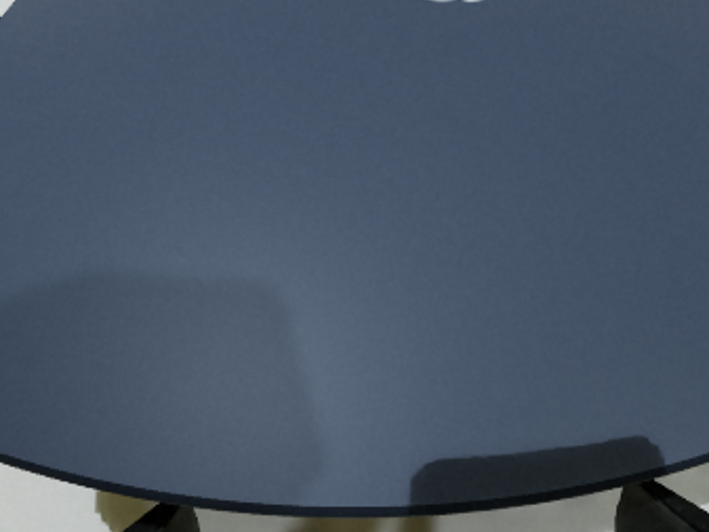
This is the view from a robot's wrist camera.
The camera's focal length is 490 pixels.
The spot at (310, 152) vs the spot at (463, 518), which is nearer the lens? That would be the spot at (310, 152).
I'd like the distance from the camera to the spot at (129, 232). I need it in cm. The spot at (129, 232) sits about 7.0 centimetres away.
depth of the spot at (173, 295)
I need it in cm. 6.5 centimetres from the camera.
Does the spot at (398, 114) sit beyond the 20 centimetres mark from the camera? (Y/N) N
Compute the depth of the spot at (304, 272) in camera coordinates. I need it in cm. I'd estimate 6.7 centimetres.
Estimate the distance between the camera and the spot at (411, 123). I need it in cm. I'd say 8.0 centimetres.
